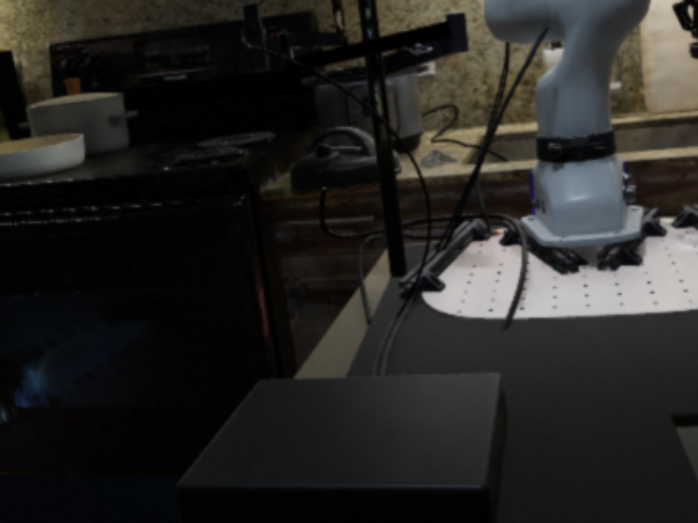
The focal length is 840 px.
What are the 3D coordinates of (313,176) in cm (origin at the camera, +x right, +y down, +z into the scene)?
(-6.6, -16.1, 158.3)

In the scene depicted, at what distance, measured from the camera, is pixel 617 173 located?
1219 millimetres

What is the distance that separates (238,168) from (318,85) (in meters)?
0.340

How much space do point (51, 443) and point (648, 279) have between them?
1.386m

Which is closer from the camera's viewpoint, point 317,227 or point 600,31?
point 600,31

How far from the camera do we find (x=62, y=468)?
1921 mm

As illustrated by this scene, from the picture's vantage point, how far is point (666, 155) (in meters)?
1.487

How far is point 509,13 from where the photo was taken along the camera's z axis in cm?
123.1

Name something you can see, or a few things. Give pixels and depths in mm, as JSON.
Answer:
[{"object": "pale pan", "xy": [17, 167], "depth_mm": 1763}, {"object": "oven door", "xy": [178, 341], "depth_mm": 1750}, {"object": "cooker lid", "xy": [356, 165], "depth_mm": 1583}]

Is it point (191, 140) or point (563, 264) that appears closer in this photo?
point (563, 264)

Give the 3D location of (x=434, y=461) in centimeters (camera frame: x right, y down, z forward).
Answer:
(6.4, 14.9, 63.3)

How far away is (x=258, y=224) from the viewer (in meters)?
1.672

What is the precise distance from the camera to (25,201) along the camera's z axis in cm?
174.9

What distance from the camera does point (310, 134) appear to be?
2.017m

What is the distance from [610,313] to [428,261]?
31.6cm

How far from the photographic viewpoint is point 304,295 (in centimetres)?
175.2

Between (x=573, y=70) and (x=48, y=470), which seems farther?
(x=48, y=470)

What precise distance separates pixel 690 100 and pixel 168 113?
1.324 m
